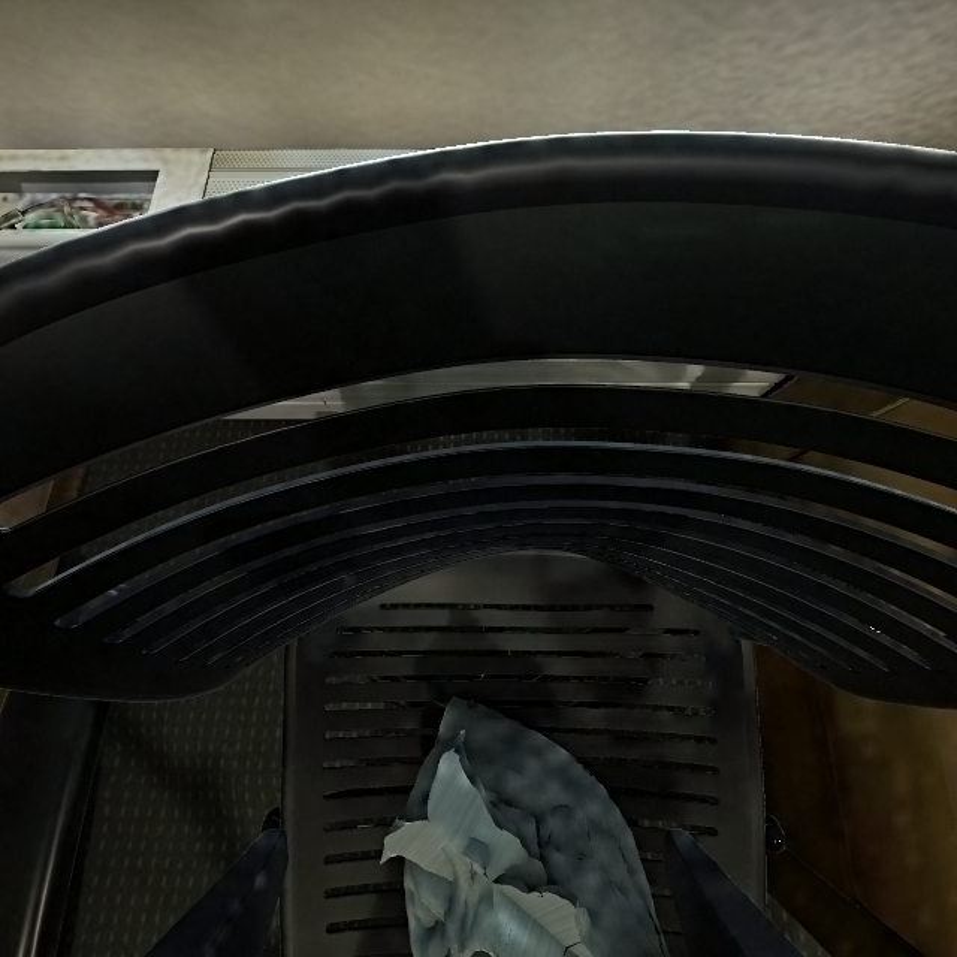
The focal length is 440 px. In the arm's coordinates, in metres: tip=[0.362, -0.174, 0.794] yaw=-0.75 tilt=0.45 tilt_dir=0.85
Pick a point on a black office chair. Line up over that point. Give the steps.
Black office chair: pixel (494, 539)
Going straight down, the gripper lands at: (483, 626)
Offset right in the image ≈ 0.008 m
Offset up in the image ≈ 0.088 m
Image right, in the arm's axes = (cos(yaw), sin(yaw)) = (cos(-0.75), sin(-0.75)) = (0.732, -0.682)
Image up, in the arm's axes = (-sin(yaw), cos(yaw)) = (0.682, 0.732)
Move = offset right × image right + offset up × image up = 0.008 × (0.732, -0.682) + 0.088 × (0.682, 0.732) = (0.066, 0.059) m
Goal = tip + move = (0.362, -0.174) + (0.066, 0.059) = (0.428, -0.115) m
Length of the move = √(0.066² + 0.059²) = 0.089 m
Lined up before the move (within 0.02 m)? 0.089 ≥ 0.02, so no
